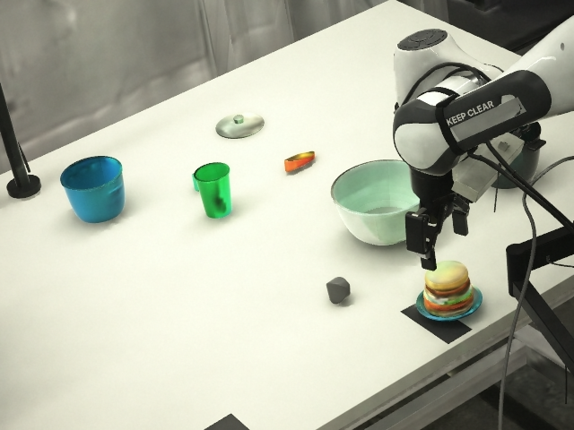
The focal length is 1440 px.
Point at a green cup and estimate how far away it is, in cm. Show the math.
Pixel: (217, 202)
Endpoints: (211, 163), (214, 218)
Size in pixels = √((214 − 211)² + (218 − 163)²) = 55 px
Physical size ≈ 9.3 cm
Distance from the camera = focal length × physical size / size in pixels = 1440 × 9.3 / 55 = 243.5 cm
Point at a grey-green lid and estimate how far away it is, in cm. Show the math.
Pixel: (235, 130)
Endpoints: (216, 130), (263, 120)
Size in pixels = √((263 − 216)² + (130 − 120)²) = 48 px
Physical size ≈ 8.9 cm
Distance from the camera = focal length × physical size / size in pixels = 1440 × 8.9 / 48 = 267.0 cm
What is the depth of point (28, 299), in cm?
230.4
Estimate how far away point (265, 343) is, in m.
2.126
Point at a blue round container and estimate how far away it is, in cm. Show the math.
Pixel: (91, 182)
Endpoints: (65, 192), (124, 186)
Size in pixels = √((124 − 65)² + (192 − 186)²) = 59 px
Physical size ≈ 10.0 cm
Distance from the camera = focal length × physical size / size in pixels = 1440 × 10.0 / 59 = 244.1 cm
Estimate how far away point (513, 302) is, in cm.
212.5
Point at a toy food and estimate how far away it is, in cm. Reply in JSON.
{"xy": [457, 292], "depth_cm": 208.6}
